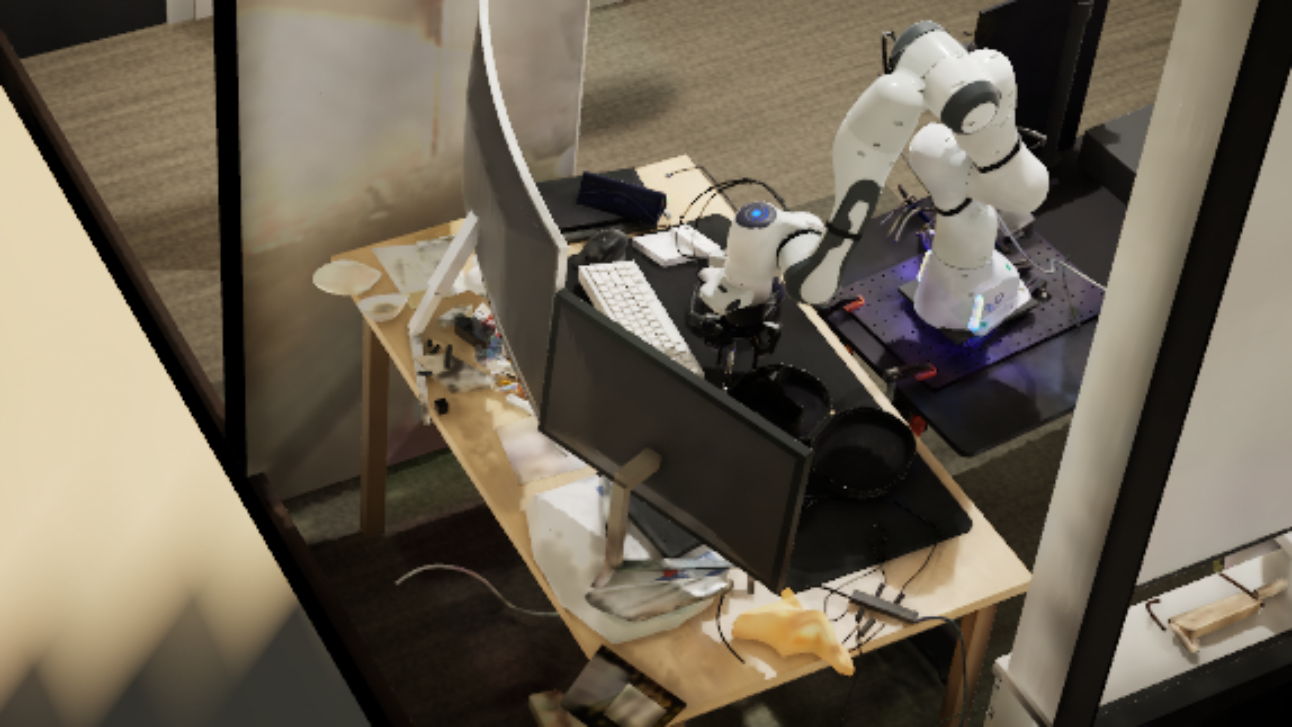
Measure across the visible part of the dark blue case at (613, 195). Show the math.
Real size ≈ 16.6 cm
Edge pixels: (580, 186), (663, 210)
Size in pixels = sqrt((663 - 580)^2 + (210 - 186)^2) = 86 px
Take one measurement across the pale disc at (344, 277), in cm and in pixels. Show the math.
Real size ≈ 12.3 cm
Edge pixels: (312, 277), (379, 277)
Size in pixels = 379 - 312 = 67 px
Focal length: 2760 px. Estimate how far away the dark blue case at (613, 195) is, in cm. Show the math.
Distance = focal length * real size / size in pixels = 2760 * 16.6 / 86 = 532.7 cm
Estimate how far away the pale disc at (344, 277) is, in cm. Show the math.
Distance = focal length * real size / size in pixels = 2760 * 12.3 / 67 = 506.7 cm
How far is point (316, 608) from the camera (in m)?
5.40
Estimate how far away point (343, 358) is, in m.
5.51
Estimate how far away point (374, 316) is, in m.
5.00
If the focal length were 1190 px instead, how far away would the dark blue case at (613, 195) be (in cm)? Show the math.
Distance = focal length * real size / size in pixels = 1190 * 16.6 / 86 = 229.7 cm
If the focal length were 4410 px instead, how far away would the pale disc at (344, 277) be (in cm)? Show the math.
Distance = focal length * real size / size in pixels = 4410 * 12.3 / 67 = 809.6 cm
